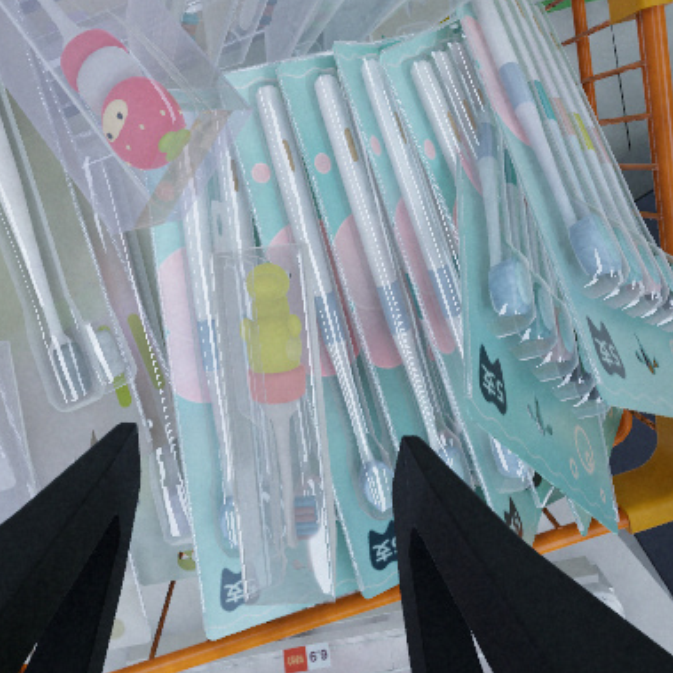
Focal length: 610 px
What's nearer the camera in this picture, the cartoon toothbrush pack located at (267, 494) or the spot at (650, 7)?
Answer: The cartoon toothbrush pack located at (267, 494)
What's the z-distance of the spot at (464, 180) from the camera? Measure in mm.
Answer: 236 mm
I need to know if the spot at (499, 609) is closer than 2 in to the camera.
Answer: No
